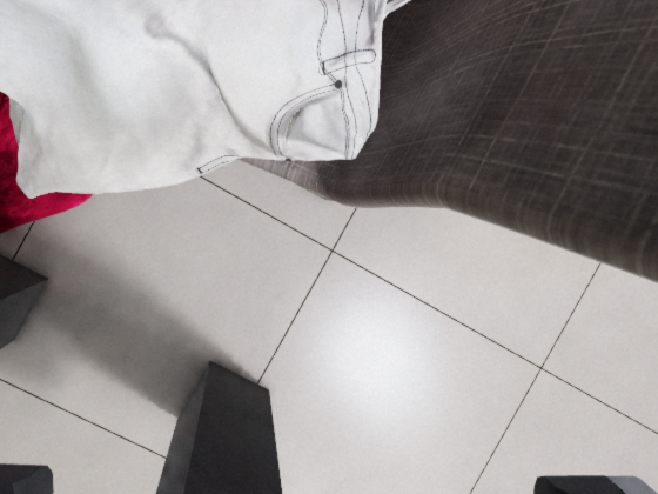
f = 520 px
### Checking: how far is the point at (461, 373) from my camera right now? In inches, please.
I'd say 46.1 in.

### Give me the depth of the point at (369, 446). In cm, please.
Maybe 115.5 cm.

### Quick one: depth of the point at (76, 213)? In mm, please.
1004 mm or so.

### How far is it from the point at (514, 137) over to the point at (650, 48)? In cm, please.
Roughly 9.2 cm in a straight line.

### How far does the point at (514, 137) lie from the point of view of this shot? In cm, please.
Close to 37.2 cm.

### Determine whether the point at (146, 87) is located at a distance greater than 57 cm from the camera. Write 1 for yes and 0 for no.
0

